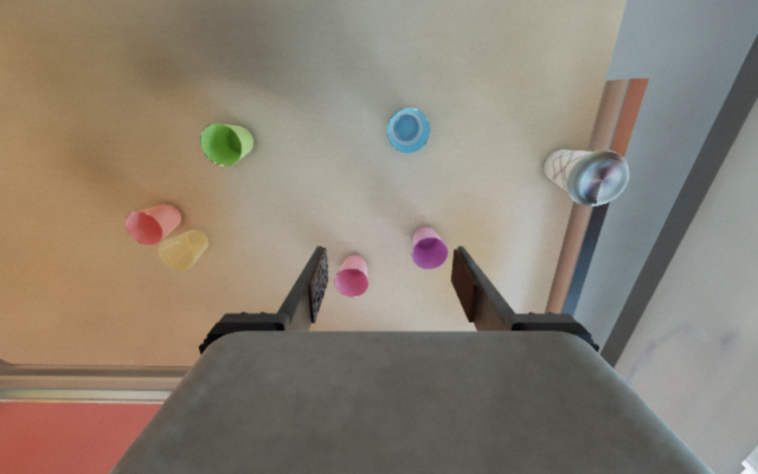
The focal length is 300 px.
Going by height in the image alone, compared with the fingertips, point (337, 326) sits lower.
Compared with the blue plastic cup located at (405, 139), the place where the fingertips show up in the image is lower.
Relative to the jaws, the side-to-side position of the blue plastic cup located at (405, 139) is 4.3 centimetres to the right.
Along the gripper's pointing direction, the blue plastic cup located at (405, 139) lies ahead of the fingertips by 42.1 centimetres.
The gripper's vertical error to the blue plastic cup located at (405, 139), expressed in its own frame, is 5.2 centimetres up.
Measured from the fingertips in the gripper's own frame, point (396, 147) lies 2.3 centimetres to the right, 4.0 centimetres up and 38.3 centimetres forward.
